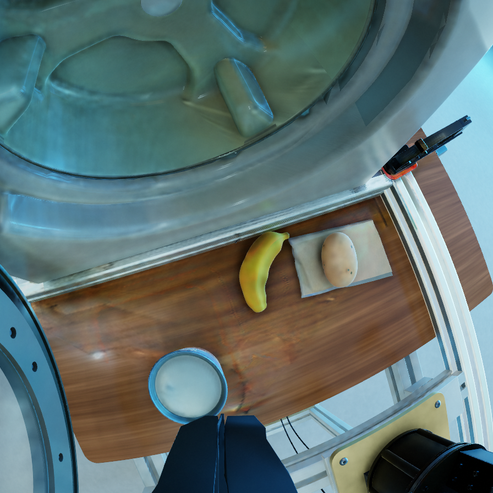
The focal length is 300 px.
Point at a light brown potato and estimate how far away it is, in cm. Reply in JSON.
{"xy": [343, 249], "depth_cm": 29.5}
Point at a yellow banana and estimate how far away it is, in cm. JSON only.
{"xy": [260, 256], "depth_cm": 30.0}
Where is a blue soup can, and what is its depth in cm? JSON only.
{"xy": [188, 398], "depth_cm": 21.2}
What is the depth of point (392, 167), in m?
0.317
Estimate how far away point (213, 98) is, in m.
0.262
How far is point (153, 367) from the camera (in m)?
0.212
